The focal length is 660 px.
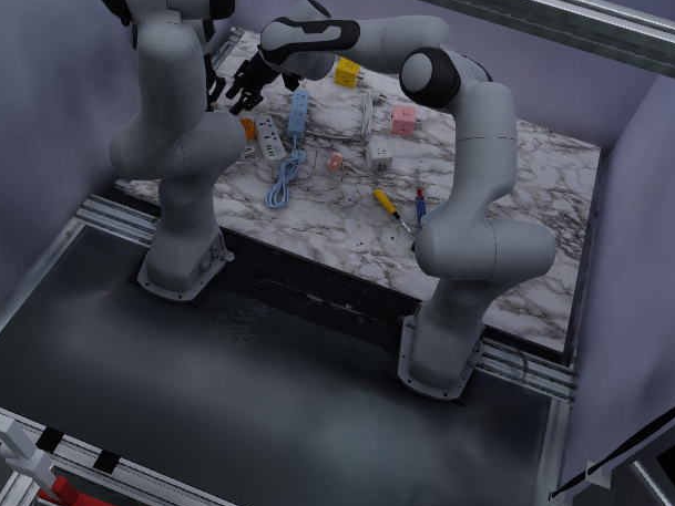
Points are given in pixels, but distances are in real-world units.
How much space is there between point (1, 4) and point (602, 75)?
140.8 centimetres

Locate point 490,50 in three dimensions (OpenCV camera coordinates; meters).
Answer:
(0.417, -0.553, 1.804)

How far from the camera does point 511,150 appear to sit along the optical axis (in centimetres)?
115.7

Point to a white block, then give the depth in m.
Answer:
[275, 146], 1.714 m

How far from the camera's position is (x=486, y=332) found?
1511 millimetres

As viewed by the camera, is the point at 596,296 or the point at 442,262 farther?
the point at 596,296

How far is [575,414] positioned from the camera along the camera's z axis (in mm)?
1386

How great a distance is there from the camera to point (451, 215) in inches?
45.51

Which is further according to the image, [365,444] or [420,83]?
[365,444]

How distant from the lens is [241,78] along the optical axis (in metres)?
1.65

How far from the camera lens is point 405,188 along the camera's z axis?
1717mm

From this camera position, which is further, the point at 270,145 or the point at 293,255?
the point at 270,145

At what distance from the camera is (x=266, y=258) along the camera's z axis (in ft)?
5.08

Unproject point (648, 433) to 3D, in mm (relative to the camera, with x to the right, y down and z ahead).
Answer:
(449, 261, 952)

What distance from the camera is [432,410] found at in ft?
4.50

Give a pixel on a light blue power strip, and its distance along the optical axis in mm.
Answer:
(294, 127), 1748 mm

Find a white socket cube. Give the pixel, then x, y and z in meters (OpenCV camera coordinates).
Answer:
[380, 163], at (0.112, -0.232, 1.710)

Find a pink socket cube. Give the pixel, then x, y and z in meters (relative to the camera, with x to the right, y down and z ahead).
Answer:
(398, 127), at (0.166, -0.340, 1.800)

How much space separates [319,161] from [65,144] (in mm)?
618

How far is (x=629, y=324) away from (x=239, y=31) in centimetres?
142.4

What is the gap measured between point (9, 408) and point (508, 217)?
1214 mm
